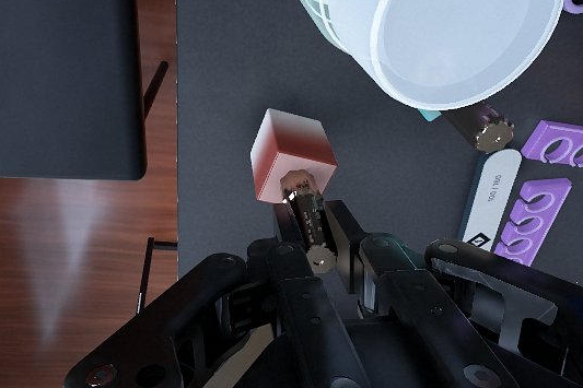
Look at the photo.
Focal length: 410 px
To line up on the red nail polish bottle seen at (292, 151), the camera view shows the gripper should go up.
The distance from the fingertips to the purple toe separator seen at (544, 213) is 21.3 cm.
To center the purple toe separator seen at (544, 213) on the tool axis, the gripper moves 18.4 cm right and 4.2 cm down.
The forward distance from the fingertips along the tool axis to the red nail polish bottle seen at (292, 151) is 2.0 cm.
